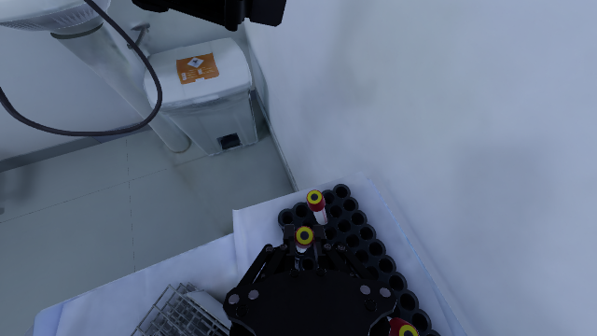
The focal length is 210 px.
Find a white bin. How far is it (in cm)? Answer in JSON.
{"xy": [206, 88], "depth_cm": 76.7}
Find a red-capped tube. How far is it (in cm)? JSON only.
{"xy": [315, 205], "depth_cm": 18.3}
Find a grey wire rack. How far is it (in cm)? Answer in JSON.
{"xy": [211, 307], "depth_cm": 19.0}
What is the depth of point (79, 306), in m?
0.212
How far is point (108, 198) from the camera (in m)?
1.067
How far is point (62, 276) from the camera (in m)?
0.907
